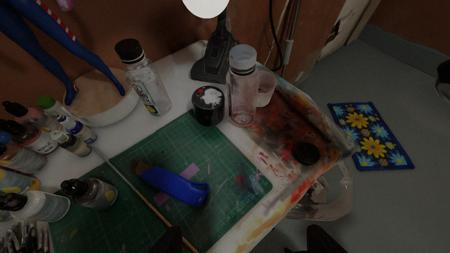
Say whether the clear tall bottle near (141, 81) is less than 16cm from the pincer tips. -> No.
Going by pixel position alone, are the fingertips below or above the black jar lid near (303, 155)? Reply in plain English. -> In the 2D image, the fingertips are below the black jar lid near (303, 155).
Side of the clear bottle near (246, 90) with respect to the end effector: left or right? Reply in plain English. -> Right, I think.
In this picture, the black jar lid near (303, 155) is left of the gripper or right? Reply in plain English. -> That's right.
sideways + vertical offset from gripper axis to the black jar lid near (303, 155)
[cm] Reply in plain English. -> The gripper should go 11.8cm right and 7.3cm down.
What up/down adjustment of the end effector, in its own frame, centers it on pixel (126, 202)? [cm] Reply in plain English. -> For the arm to point straight at pixel (126, 202), its up/down shift in the gripper's own frame is 12.9cm down.
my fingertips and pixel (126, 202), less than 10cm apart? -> No.
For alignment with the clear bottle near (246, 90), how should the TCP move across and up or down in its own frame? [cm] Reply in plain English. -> It's 1.6cm right and 3.5cm up in the gripper's frame.
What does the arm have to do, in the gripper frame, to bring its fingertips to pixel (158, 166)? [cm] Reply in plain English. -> In the gripper's own frame, the offset from the fingertips to pixel (158, 166) is 12.8cm left, 9.0cm down and 18.2cm forward.
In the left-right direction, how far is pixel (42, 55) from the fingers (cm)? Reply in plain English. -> 29.9cm left, roughly.
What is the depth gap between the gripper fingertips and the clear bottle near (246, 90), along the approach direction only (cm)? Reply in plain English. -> The clear bottle near (246, 90) is 20.4cm ahead.
